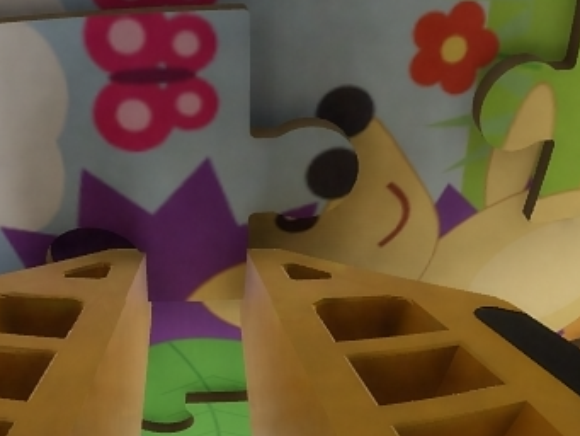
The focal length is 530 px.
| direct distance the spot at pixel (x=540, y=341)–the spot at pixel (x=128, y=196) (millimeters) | 50 |
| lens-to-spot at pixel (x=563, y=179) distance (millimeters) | 76 |
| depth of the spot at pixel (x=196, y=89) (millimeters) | 58 |
